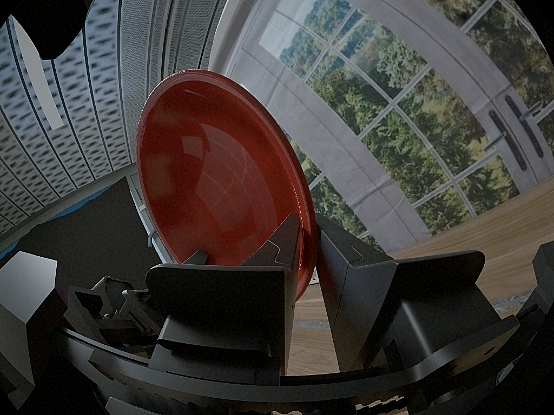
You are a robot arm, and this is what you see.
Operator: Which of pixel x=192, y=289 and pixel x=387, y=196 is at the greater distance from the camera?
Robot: pixel x=387, y=196
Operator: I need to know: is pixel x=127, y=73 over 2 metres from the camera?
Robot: no
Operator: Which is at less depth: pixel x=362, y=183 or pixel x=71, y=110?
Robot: pixel x=362, y=183
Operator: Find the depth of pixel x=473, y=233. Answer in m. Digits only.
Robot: 0.303
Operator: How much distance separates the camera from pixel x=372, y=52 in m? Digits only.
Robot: 0.361
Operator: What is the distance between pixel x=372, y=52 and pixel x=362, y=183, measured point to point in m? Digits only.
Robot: 0.308
